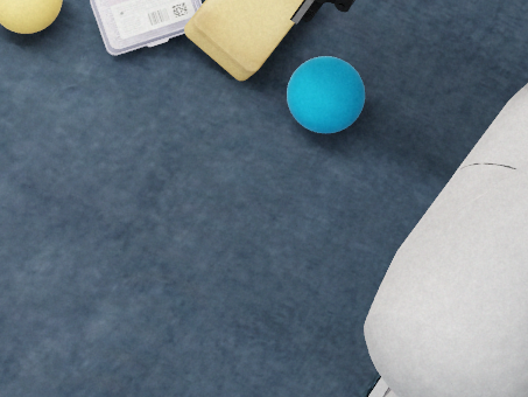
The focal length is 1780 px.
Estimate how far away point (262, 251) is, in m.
1.431
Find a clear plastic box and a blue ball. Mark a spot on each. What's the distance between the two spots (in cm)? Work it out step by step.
Clear plastic box: at (122, 12), depth ≈ 153.4 cm
Blue ball: at (326, 105), depth ≈ 144.1 cm
Offset across the image ≈ 17.8 cm
Depth offset = 153.4 - 144.1 = 9.3 cm
Distance = √(offset across the image² + depth offset²) = √(17.8² + 9.3²) = 20.1 cm
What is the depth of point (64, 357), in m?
1.395
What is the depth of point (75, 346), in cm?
139.9
